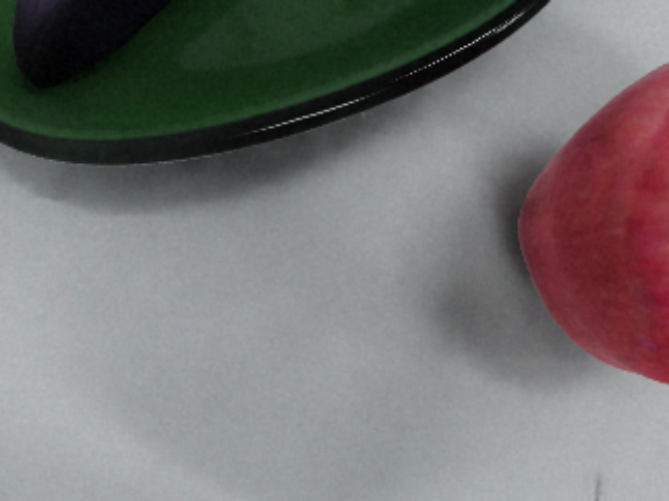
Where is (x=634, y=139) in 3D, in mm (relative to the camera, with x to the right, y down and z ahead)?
(47, -20, 63)

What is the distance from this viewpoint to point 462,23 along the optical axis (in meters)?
0.095

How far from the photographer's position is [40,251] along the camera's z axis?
0.132 meters

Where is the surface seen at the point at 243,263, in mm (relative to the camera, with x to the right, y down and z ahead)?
(-25, 3, 126)

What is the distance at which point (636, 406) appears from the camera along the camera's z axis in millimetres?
114

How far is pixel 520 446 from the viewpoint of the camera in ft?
0.381

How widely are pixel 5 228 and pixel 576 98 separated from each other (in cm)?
18.7

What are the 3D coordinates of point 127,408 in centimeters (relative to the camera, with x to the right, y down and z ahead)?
(-6.4, 4.5, 12.6)

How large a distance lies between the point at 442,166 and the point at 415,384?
60 mm

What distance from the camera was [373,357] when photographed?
0.398 feet

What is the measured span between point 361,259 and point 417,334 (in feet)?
0.081

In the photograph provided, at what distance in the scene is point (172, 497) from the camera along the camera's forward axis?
123 millimetres

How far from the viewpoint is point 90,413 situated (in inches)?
4.99

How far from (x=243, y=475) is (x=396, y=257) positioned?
7.6 cm

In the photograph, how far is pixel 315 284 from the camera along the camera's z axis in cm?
12.4

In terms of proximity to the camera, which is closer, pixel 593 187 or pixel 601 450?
pixel 593 187

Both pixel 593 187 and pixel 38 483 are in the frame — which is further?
pixel 38 483

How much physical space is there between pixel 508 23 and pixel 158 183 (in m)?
0.101

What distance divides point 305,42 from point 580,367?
0.121m

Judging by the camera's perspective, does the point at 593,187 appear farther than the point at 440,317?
No

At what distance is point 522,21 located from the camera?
94 mm
